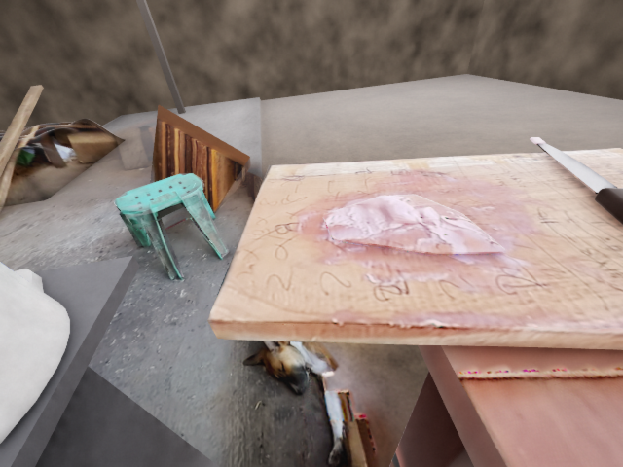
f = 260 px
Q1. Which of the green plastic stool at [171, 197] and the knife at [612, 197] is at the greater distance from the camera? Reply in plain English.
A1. Of the pair the green plastic stool at [171, 197] and the knife at [612, 197], the one farther out is the green plastic stool.

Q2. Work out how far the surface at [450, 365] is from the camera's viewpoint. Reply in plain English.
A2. The surface at [450, 365] is at a depth of 0.128 m.

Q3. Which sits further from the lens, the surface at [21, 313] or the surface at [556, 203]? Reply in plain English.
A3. Comparing the surface at [21, 313] and the surface at [556, 203], the more distant object is the surface at [556, 203].

